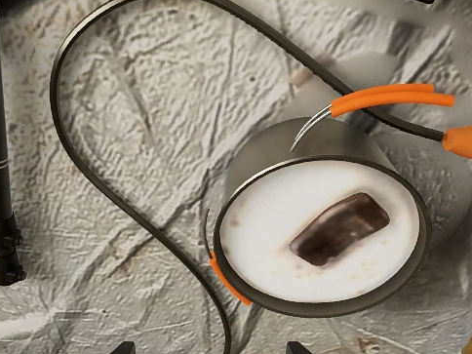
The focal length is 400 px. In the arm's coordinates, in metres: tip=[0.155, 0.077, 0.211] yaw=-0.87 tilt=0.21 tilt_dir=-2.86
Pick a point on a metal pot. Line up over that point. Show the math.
Metal pot: at (264, 193)
Where the gripper would land: (228, 136)
Gap right in the image ≈ 0.023 m
Gap up in the image ≈ -0.007 m
Image right, in the arm's axes = (cos(yaw), sin(yaw)) = (cos(-0.87), sin(-0.87)) = (0.645, -0.764)
Image up, in the arm's axes = (-sin(yaw), cos(yaw)) = (0.764, 0.645)
Move = gap right · image right + gap up · image up = 0.023 · (0.645, -0.764) + (-0.007) · (0.764, 0.645) = (0.009, -0.022) m
Target = tip + move = (0.155, 0.077) + (0.009, -0.022) = (0.164, 0.055) m
Length of the move = √(0.009² + (-0.022)²) = 0.024 m
Lined up before moving (within 0.02 m)? 0.024 ≥ 0.02, so no
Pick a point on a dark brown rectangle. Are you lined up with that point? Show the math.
Dark brown rectangle: at (346, 226)
Where the gripper would land: (228, 136)
Gap right in the image ≈ 0.072 m
Gap up in the image ≈ -0.024 m
Image right, in the arm's axes = (cos(yaw), sin(yaw)) = (cos(-0.87), sin(-0.87)) = (0.645, -0.764)
Image up, in the arm's axes = (-sin(yaw), cos(yaw)) = (0.764, 0.645)
Move = gap right · image right + gap up · image up = 0.072 · (0.645, -0.764) + (-0.024) · (0.764, 0.645) = (0.028, -0.070) m
Target = tip + move = (0.155, 0.077) + (0.028, -0.070) = (0.183, 0.007) m
Length of the move = √(0.028² + (-0.070)²) = 0.075 m
Lined up (within 0.02 m)? 0.075 ≥ 0.02, so no
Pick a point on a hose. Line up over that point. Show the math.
Hose: at (282, 41)
Where the gripper would land: (228, 136)
Gap right in the image ≈ 0.030 m
Gap up in the image ≈ 0.070 m
Image right, in the arm's axes = (cos(yaw), sin(yaw)) = (cos(-0.87), sin(-0.87)) = (0.645, -0.764)
Image up, in the arm's axes = (-sin(yaw), cos(yaw)) = (0.764, 0.645)
Move = gap right · image right + gap up · image up = 0.030 · (0.645, -0.764) + 0.070 · (0.764, 0.645) = (0.073, 0.022) m
Target = tip + move = (0.155, 0.077) + (0.073, 0.022) = (0.228, 0.099) m
Length of the move = √(0.073² + 0.022²) = 0.076 m
Lined up before moving (within 0.02 m)? 0.076 ≥ 0.02, so no
